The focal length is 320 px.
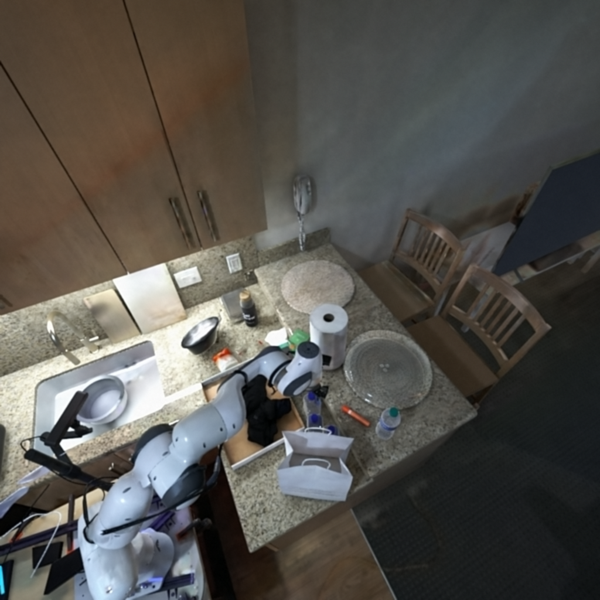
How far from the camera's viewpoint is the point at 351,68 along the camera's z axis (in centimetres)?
133.0

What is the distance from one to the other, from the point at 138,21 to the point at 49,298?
0.867 meters

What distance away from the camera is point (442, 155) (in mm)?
1899

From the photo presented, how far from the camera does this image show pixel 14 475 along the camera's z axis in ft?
4.222

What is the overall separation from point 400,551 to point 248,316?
4.979 feet

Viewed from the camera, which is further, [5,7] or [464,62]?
[464,62]

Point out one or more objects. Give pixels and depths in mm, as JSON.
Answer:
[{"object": "chair", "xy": [440, 338], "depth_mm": 1845}, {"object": "cabinet door", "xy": [60, 70], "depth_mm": 730}, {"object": "clear round disc", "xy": [384, 364], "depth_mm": 1373}]

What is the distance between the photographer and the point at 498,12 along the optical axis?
144.4cm

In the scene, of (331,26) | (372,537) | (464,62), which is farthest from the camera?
(372,537)

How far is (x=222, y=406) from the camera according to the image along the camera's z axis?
833 mm

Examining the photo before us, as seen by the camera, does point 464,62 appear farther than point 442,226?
No

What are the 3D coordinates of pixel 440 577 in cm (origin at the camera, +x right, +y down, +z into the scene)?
(73.2, 144.1, 168.0)

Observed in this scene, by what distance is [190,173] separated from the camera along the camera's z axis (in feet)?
3.323

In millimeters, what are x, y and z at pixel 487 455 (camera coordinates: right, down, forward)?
(1183, 983, 2044)

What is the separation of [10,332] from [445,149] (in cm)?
240.2

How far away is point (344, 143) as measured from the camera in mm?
1556

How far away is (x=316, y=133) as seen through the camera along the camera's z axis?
1459 mm

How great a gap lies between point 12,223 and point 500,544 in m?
2.580
